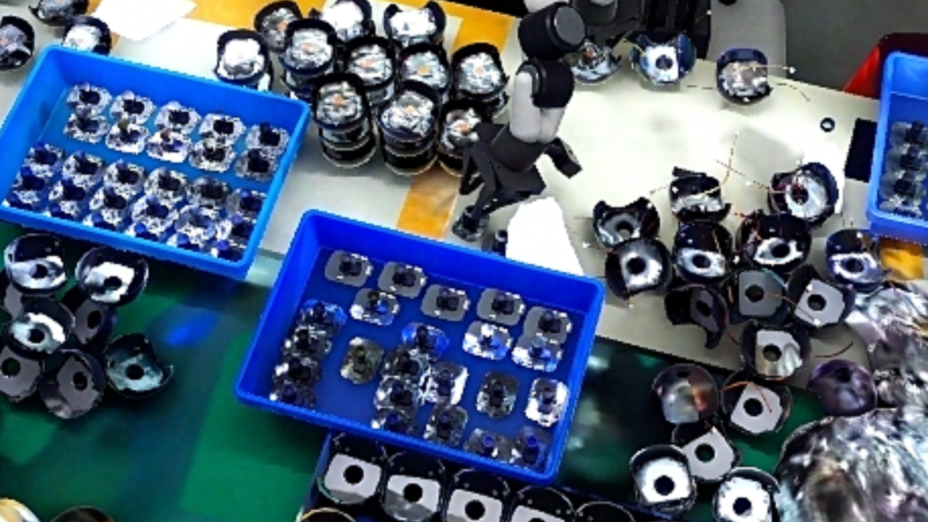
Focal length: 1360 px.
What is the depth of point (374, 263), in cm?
173.4
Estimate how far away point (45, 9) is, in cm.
190.2
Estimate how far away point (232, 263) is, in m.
1.661
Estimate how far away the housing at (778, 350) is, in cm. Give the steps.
Actual size ≈ 8.3 cm
Opposite edges: (739, 347), (809, 353)
Size in pixels = √((809 − 739)² + (353 − 347)²) = 70 px
Distance = focal length × actual size ÷ size in pixels = 1360 × 8.3 ÷ 70 = 161.3 cm
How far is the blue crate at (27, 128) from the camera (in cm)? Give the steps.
Actual size ≈ 38.6 cm
Opposite edges: (2, 123), (280, 192)
Size in pixels = √((280 − 2)² + (192 − 123)²) = 286 px
Distance = focal length × actual size ÷ size in pixels = 1360 × 38.6 ÷ 286 = 183.6 cm
